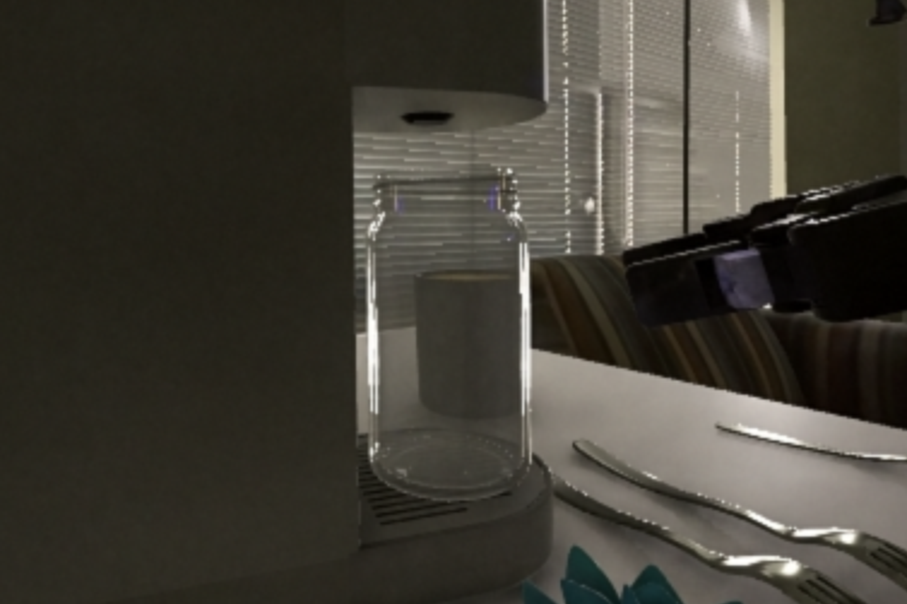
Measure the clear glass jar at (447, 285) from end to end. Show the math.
Physical size ≈ 13.4 cm
Edge pixels: (446, 168), (449, 500)
Apparent size = √((449 − 446)² + (500 − 168)²) = 332 px
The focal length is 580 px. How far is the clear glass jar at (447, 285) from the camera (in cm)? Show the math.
Distance = focal length × physical size / apparent size = 580 × 13.4 / 332 = 23.4 cm
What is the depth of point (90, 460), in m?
0.180
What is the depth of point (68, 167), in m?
0.179
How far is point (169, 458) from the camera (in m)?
0.187
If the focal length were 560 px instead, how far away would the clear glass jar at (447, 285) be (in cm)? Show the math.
Distance = focal length × physical size / apparent size = 560 × 13.4 / 332 = 22.6 cm
